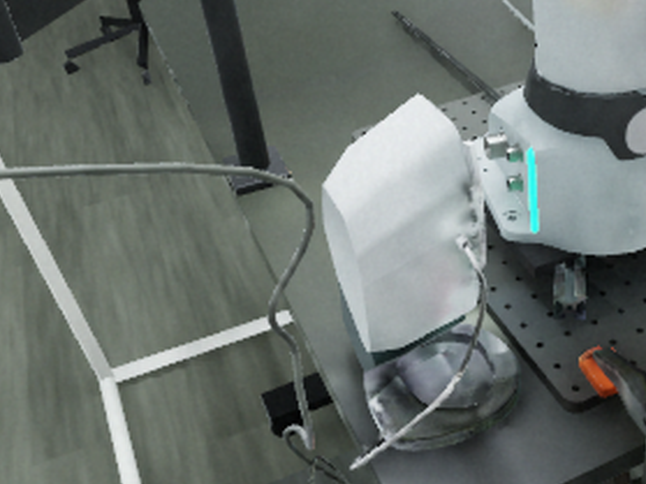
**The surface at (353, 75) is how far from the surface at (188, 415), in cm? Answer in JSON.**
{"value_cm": 104.0}

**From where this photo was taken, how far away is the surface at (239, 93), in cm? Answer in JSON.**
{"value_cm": 83.6}

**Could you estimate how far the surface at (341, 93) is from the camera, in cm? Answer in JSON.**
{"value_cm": 103.3}

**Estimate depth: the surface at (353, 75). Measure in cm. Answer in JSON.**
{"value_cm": 107.0}

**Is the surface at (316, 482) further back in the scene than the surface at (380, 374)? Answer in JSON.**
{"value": true}

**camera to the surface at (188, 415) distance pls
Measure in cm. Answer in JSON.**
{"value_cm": 186.0}

